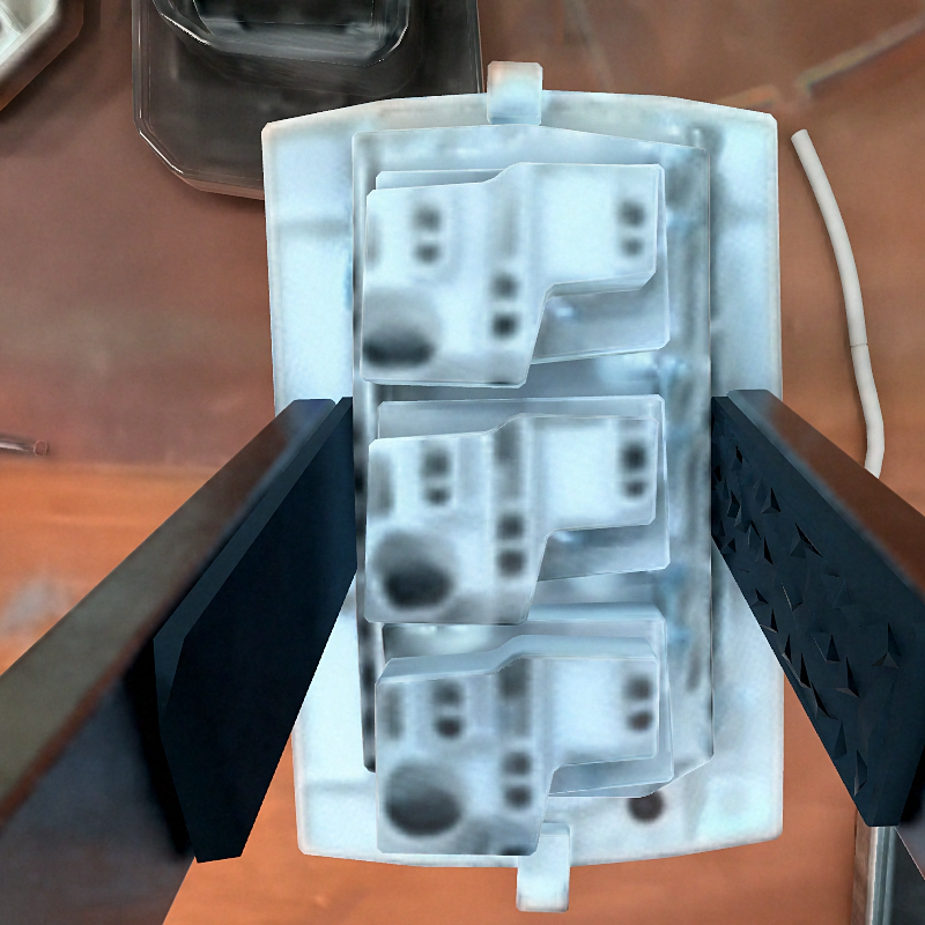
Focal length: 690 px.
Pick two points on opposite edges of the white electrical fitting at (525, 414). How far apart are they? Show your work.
Real size ~ 12.0 cm
Edges: (518, 62), (535, 912)
Size in pixels = sqrt((535 - 518)**2 + (912 - 62)**2) = 850 px
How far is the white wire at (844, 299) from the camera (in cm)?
14.9
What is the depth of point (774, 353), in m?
0.099
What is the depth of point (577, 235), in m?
0.074
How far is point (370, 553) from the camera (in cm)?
7.6
